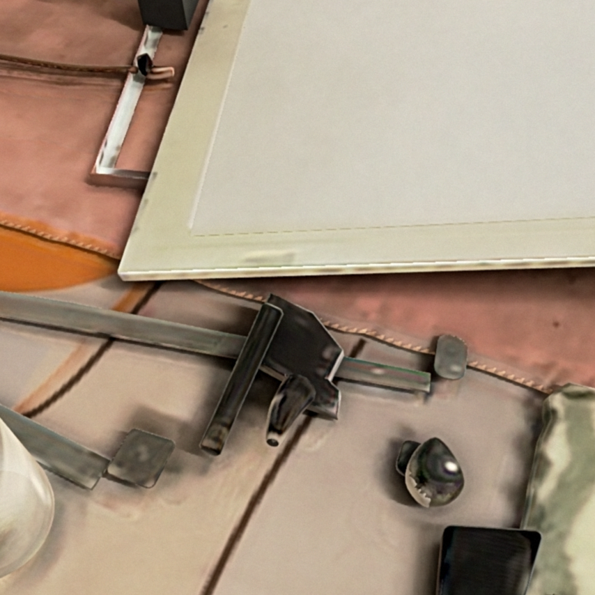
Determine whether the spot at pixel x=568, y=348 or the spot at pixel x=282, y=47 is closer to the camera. spot at pixel x=568, y=348
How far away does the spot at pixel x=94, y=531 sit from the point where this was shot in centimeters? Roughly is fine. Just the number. 19
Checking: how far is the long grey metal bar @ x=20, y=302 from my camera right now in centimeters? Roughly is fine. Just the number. 22
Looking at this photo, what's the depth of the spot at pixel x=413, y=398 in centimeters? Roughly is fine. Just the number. 21
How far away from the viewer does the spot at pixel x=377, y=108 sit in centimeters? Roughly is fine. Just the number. 22
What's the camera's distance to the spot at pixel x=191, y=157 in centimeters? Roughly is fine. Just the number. 23
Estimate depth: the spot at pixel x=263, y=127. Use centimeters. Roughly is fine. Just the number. 23
